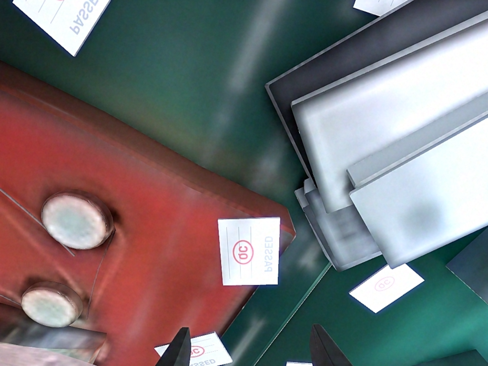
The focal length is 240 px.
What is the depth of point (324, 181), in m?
0.12
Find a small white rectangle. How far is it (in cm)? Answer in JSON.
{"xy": [393, 284], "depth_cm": 18.2}
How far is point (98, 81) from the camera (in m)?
0.13
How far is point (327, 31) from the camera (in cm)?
12.0
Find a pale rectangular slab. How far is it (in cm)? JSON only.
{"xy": [437, 210], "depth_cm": 11.4}
